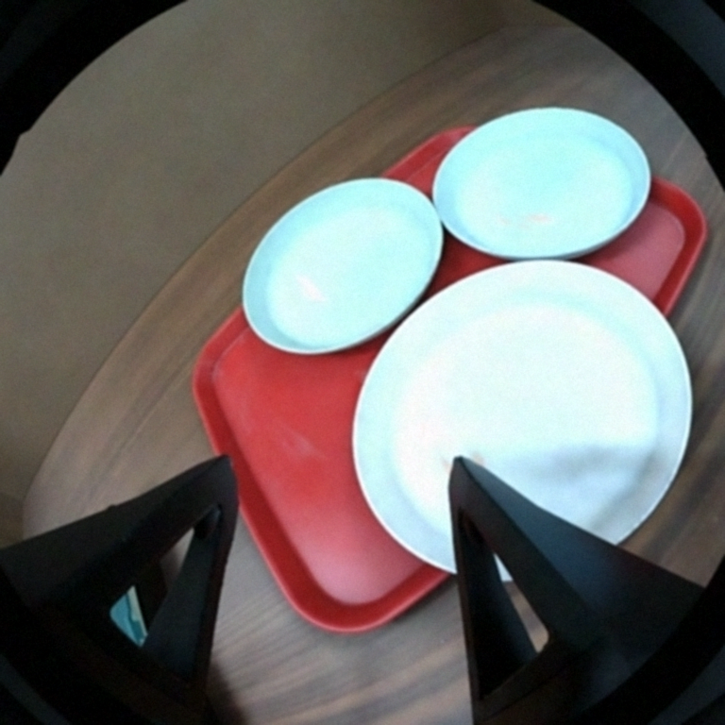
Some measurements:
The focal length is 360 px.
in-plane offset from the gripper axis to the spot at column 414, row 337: right 4.2 centimeters and down 1.3 centimeters
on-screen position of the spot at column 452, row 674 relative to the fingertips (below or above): below
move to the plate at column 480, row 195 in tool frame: right 10.8 centimeters, up 8.8 centimeters and forward 23.9 centimeters
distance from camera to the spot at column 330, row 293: 30.0 centimeters
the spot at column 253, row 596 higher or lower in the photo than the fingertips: lower
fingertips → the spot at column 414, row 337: 15.7 centimeters
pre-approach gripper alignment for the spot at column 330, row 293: left 2.0 centimeters and up 0.1 centimeters
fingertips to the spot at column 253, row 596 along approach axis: 5.0 centimeters
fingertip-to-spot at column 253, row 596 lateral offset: left 7.1 centimeters
